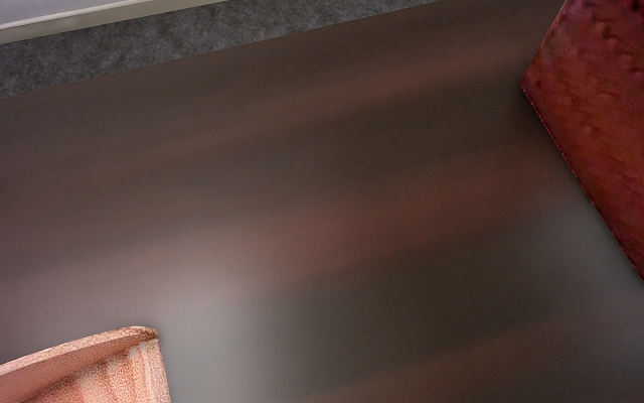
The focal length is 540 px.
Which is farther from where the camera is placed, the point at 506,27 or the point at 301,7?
the point at 301,7

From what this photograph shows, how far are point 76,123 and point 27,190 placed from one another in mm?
70

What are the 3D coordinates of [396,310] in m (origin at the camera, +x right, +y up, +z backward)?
(0.054, -0.078, -0.386)

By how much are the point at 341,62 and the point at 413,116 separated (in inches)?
3.32

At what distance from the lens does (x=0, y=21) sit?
54.77 inches

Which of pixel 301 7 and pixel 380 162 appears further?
pixel 301 7

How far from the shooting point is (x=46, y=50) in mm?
1430

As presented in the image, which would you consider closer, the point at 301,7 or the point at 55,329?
the point at 55,329

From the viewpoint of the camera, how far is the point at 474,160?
17.44 inches

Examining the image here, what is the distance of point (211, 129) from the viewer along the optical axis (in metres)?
0.456

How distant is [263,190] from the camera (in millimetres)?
429

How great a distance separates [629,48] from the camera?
0.324 metres

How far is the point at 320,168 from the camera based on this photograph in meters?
0.439

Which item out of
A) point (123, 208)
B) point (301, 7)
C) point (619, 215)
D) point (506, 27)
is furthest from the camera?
point (301, 7)

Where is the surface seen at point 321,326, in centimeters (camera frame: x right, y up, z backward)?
(0.0, -8.9, -38.1)

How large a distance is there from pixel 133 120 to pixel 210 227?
4.91 inches

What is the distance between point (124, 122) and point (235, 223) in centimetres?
13.8

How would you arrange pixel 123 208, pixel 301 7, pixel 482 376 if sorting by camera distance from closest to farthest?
pixel 482 376 → pixel 123 208 → pixel 301 7

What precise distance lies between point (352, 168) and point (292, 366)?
163 millimetres

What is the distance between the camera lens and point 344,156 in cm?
44.4

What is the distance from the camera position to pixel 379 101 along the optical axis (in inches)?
18.50

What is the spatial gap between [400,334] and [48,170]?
0.307m

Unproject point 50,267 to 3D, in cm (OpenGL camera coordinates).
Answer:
(-20.1, -4.9, -39.9)
